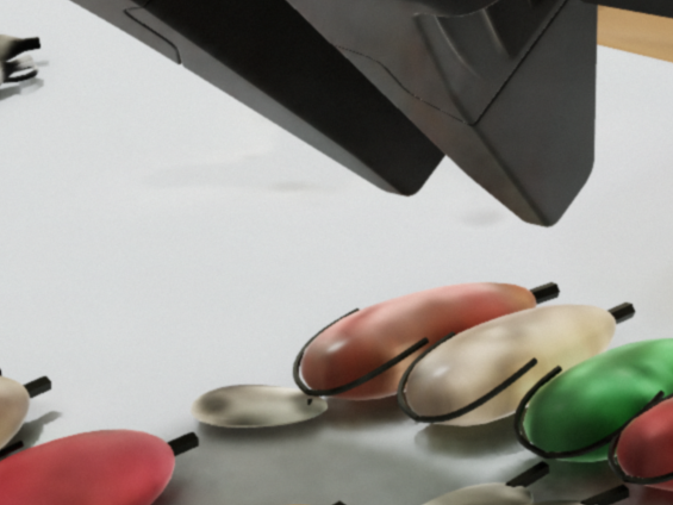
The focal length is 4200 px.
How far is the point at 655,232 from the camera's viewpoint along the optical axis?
0.59 meters

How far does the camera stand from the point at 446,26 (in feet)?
1.49

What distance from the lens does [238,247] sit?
0.60m

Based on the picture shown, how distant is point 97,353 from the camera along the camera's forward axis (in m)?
0.57

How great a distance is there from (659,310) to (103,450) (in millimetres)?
88

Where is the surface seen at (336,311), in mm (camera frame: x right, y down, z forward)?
(0, 8, 572)

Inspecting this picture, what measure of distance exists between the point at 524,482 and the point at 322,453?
3.2 cm

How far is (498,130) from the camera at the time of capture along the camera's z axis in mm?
476

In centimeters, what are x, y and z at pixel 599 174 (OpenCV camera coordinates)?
(3.8, -1.1, 61.1)

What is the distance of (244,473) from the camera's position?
20.67 inches

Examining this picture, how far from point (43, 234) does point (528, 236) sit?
7.2 cm

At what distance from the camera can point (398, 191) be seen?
51.3 centimetres

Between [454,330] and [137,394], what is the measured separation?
4.4 cm

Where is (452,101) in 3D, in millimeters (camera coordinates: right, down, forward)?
(13, -17, 463)

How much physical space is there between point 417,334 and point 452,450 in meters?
0.02

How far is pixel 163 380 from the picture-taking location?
0.56 meters

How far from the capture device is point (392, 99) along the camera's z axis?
0.47 m

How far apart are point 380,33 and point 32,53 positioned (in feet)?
0.80
